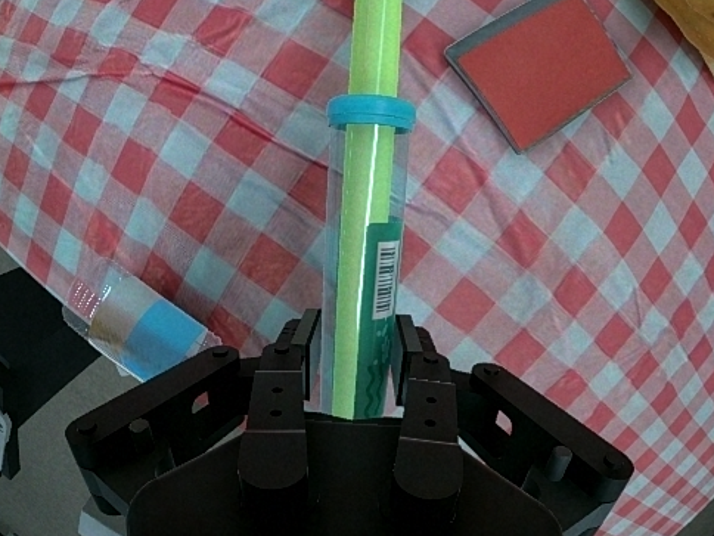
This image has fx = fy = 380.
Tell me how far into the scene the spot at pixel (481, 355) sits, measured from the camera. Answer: 26.4 cm
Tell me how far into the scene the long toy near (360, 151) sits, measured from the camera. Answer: 12.0 cm
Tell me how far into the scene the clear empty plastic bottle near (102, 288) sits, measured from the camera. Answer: 20.8 cm
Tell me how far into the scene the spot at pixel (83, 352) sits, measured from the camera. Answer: 47.7 cm
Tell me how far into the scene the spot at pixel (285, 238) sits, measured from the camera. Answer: 24.6 cm
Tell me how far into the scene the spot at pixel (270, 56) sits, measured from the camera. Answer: 21.5 cm
